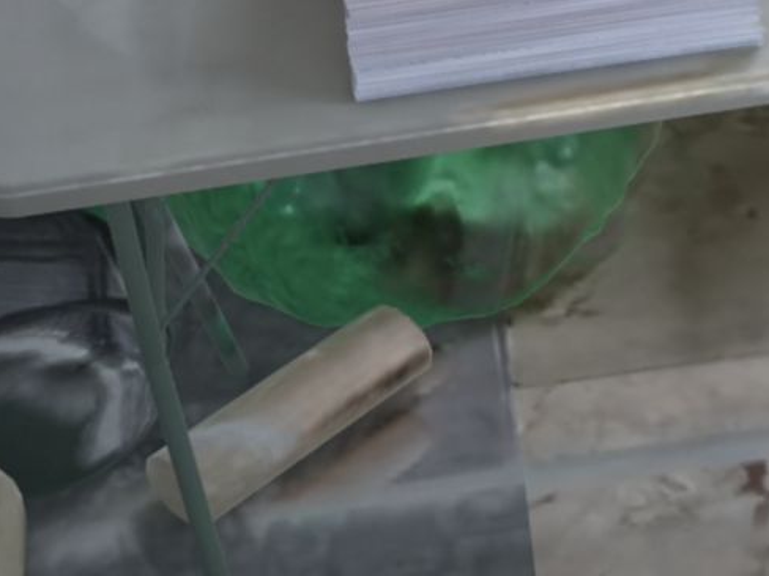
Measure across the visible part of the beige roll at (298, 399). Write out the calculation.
Physical size ≈ 9.8 cm
Edge pixels: (278, 370), (327, 439)
Size in the image = √((327 - 278)² + (439 - 370)²) = 85 px
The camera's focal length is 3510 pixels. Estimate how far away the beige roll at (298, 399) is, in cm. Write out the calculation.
Depth = focal length · physical size / size in the image = 3510 · 9.8 / 85 = 404.7 cm
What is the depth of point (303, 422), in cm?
391.9
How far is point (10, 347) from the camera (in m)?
3.882
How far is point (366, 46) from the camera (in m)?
3.253
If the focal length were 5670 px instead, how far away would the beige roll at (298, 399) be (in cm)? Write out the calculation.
Depth = focal length · physical size / size in the image = 5670 · 9.8 / 85 = 653.7 cm
